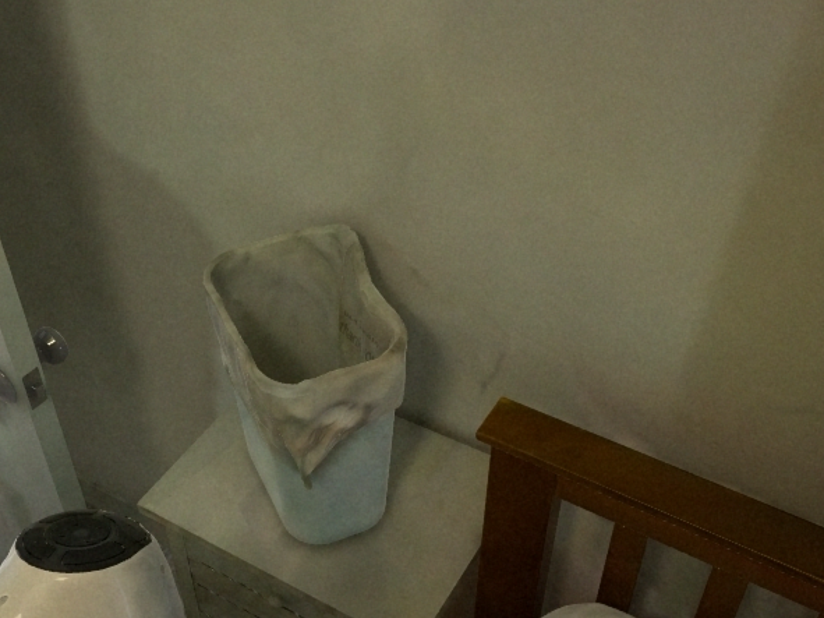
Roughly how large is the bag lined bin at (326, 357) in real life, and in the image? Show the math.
True size: about 36.8 cm
Opposite edges: (282, 234), (368, 528)
Size in pixels = sqrt((368 - 282)^2 + (528 - 234)^2) = 306 px
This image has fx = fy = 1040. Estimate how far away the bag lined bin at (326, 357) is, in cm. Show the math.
Depth = focal length * true size / size in pixels = 1040 * 36.8 / 306 = 125.1 cm
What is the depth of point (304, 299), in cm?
130.6
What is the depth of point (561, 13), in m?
0.946
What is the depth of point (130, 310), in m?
1.679
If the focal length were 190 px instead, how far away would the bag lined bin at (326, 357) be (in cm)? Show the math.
Depth = focal length * true size / size in pixels = 190 * 36.8 / 306 = 22.8 cm
